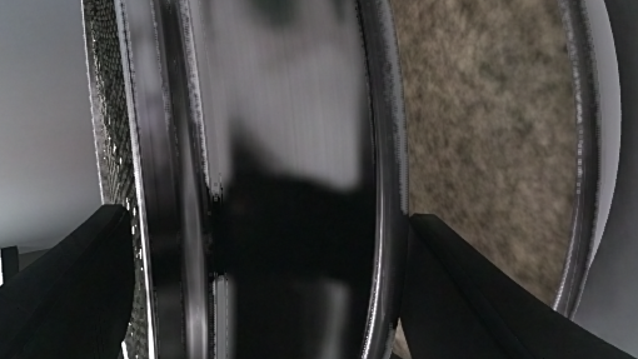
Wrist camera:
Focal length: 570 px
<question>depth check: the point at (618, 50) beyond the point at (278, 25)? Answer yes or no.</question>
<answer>Yes.</answer>
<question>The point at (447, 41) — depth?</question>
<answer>About 165 mm.</answer>
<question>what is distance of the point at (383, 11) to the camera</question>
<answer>About 103 mm.</answer>
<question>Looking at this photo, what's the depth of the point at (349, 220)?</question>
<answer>About 111 mm.</answer>
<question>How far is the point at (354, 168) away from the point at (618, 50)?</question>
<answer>About 84 mm.</answer>
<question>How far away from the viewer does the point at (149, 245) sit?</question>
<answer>About 99 mm.</answer>
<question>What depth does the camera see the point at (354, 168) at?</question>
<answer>About 109 mm.</answer>
